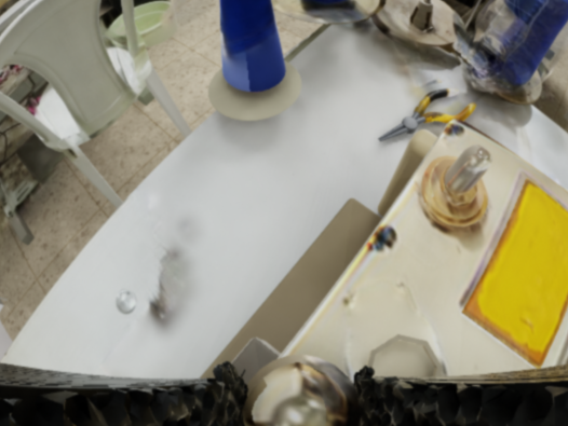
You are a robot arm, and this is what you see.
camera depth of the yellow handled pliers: 37 cm
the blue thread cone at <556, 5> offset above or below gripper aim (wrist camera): Up by 28 cm
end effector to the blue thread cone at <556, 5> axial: 16 cm
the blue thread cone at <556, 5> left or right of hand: Right
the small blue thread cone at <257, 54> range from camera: 30 cm
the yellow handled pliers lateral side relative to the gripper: Right
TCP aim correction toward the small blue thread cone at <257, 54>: Left by 4 cm / up by 21 cm
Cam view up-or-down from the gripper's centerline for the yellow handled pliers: Up
